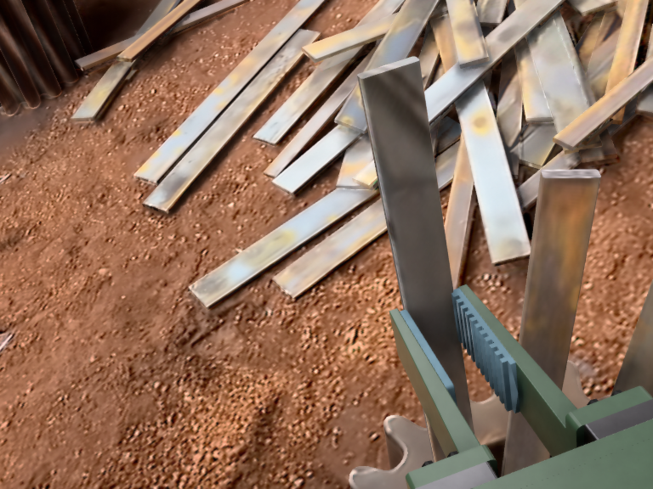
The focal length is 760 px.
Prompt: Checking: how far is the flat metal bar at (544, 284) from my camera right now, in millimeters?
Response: Measured from the camera, the flat metal bar at (544, 284) is 307mm away.

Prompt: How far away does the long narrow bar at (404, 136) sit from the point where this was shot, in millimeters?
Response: The distance from the camera to the long narrow bar at (404, 136) is 250mm.

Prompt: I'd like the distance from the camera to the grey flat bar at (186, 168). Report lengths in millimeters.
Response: From the viewpoint of this photo, the grey flat bar at (186, 168) is 761mm away.

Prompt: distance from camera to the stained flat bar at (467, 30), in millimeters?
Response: The stained flat bar at (467, 30) sits 777mm from the camera.

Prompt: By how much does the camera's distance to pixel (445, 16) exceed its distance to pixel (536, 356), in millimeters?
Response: Seen from the camera, pixel (445, 16) lies further off than pixel (536, 356) by about 505mm.

